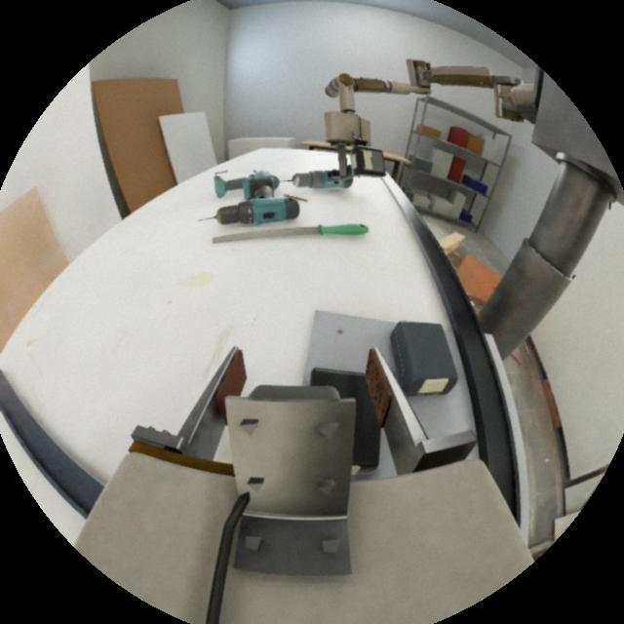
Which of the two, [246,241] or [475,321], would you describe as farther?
[246,241]

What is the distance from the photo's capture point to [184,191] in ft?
2.044

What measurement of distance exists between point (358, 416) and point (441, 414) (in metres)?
0.104

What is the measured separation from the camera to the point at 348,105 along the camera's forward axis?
43.9cm

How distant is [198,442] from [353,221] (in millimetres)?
512

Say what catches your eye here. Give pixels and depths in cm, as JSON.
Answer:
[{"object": "green handled file", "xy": [240, 236], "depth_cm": 39.4}, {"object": "teal impact driver", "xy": [222, 184], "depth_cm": 53.4}]

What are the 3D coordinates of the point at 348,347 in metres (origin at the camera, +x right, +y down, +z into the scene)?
(0.040, 0.039, 0.248)

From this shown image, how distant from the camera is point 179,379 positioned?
207 millimetres

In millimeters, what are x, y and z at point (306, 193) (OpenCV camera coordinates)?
(-16, -346, 614)

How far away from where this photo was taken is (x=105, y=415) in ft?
0.522

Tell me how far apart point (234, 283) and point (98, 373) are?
0.228 m

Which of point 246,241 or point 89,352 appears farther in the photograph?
point 246,241

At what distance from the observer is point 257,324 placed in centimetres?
26.9

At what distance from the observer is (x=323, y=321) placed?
0.890 ft

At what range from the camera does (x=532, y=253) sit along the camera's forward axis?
1.033 feet

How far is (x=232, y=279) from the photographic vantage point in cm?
32.1

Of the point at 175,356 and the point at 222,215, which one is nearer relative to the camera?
the point at 175,356

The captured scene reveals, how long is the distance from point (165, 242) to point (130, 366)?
28.8 cm
